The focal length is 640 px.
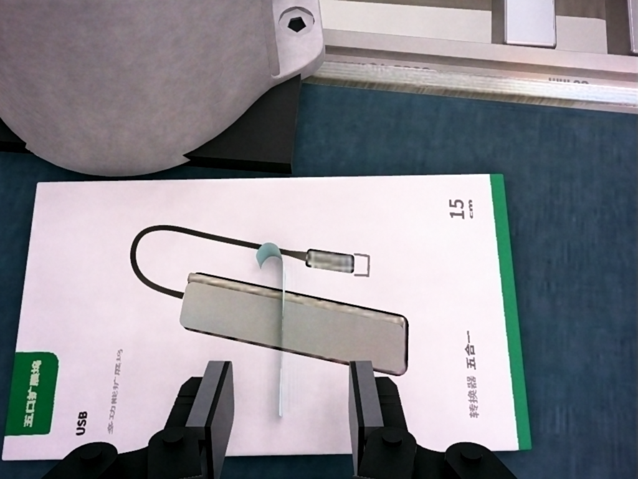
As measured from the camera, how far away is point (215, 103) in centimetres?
27.3

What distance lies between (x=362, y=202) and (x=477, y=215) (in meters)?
0.048

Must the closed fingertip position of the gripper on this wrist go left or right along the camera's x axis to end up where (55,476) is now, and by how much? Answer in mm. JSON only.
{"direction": "left", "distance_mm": 51}

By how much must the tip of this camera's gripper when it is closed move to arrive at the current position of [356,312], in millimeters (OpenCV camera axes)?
(24, -20, 56)

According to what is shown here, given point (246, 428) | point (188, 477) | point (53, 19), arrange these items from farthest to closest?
point (246, 428)
point (53, 19)
point (188, 477)

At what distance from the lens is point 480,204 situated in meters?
0.266

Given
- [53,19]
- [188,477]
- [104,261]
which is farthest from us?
[104,261]

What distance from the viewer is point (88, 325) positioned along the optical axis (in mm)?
252

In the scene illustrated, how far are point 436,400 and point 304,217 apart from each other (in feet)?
0.295

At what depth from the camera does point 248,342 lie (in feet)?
0.819

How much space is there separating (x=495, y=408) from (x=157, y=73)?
181 mm

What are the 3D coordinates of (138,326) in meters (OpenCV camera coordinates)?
(-0.072, 0.034, 0.252)

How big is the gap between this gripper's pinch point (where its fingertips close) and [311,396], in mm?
48

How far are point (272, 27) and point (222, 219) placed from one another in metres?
0.082

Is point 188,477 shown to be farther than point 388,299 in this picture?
No

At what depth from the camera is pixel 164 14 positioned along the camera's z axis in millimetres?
222

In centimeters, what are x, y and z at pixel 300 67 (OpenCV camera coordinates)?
(-0.8, -7.9, 29.3)

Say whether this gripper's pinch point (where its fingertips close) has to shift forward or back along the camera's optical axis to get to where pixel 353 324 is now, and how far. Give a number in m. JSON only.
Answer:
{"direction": "forward", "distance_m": 0.054}

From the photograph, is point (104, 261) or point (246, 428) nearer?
point (246, 428)

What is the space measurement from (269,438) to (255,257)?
0.233 ft

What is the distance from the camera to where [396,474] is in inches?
5.71

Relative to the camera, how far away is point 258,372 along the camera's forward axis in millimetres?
246

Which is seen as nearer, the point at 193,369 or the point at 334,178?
the point at 193,369

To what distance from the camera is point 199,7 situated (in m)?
0.229

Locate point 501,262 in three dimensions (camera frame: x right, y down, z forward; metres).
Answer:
(0.074, 0.009, 0.259)

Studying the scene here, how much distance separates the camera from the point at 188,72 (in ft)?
0.822

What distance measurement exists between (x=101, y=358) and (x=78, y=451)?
0.325 feet
